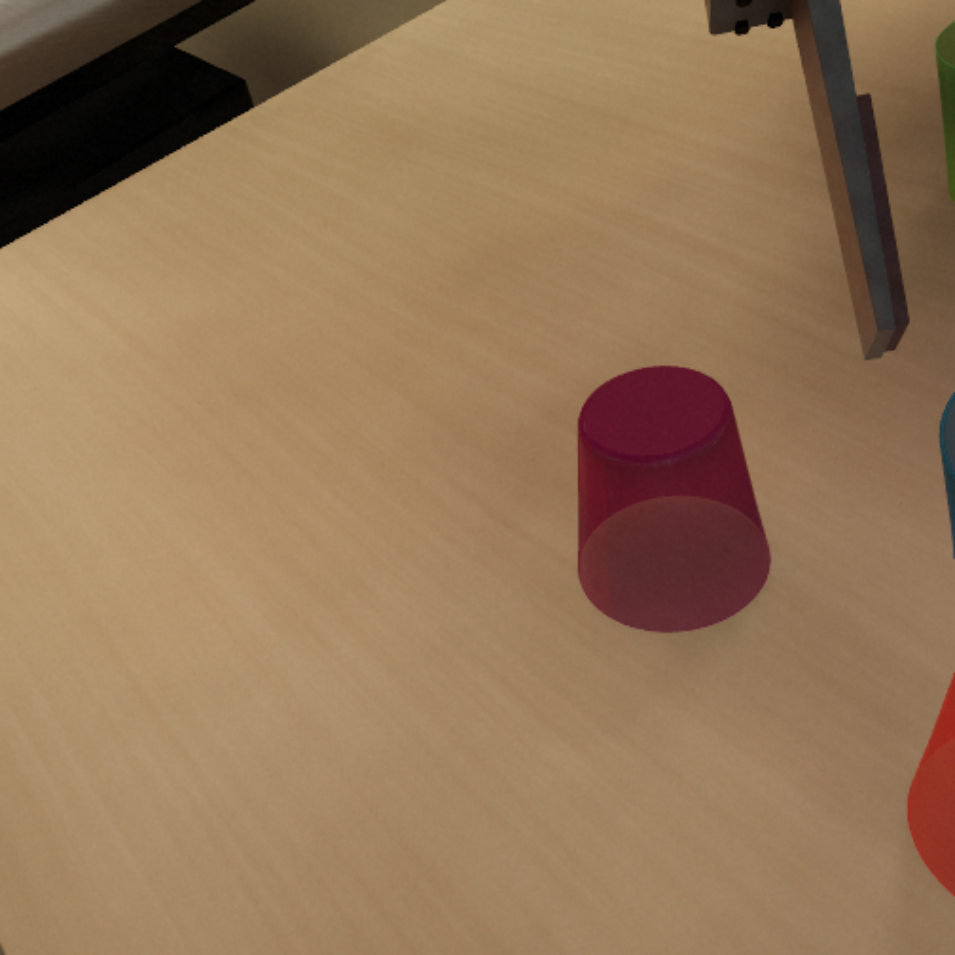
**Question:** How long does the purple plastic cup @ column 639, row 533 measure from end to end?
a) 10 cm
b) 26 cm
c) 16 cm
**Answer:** a

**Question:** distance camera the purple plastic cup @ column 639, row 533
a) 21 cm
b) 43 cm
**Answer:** b

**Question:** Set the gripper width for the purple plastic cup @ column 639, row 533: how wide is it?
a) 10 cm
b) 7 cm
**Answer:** b

